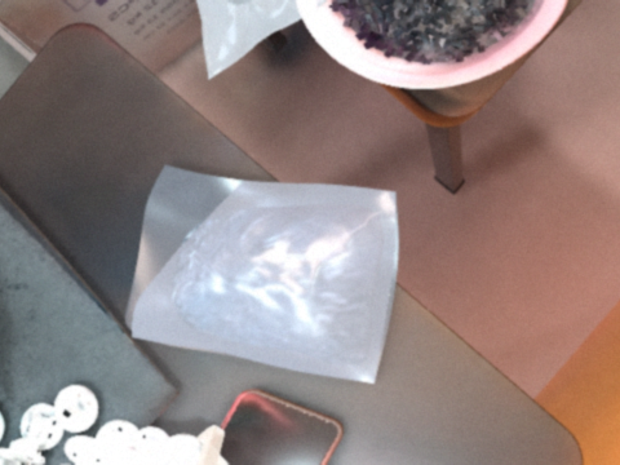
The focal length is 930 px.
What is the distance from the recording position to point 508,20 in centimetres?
63.9

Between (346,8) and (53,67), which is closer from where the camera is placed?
(346,8)

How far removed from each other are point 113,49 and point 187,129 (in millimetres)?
88

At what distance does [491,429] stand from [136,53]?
940 mm

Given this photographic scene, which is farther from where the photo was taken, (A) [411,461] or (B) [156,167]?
(B) [156,167]

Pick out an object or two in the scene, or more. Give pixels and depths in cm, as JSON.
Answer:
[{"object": "white cap", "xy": [18, 448], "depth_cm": 64.9}, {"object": "pink round container", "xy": [322, 32], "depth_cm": 64.1}]

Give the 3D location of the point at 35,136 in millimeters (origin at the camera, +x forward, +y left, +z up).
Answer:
(712, 211, 74)

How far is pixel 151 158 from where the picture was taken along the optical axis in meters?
0.695

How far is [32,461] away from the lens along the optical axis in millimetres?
671

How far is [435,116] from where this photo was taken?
2.189 feet

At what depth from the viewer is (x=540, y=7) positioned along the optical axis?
2.073 ft

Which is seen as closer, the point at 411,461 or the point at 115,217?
the point at 411,461

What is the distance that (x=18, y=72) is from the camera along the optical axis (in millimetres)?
1259

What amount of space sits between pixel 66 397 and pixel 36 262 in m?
0.102

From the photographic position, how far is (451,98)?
2.172 ft

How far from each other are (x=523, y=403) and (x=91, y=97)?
387mm

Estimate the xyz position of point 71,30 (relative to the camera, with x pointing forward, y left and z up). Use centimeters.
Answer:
(71.7, 18.4, 15.6)

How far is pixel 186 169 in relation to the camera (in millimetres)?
689
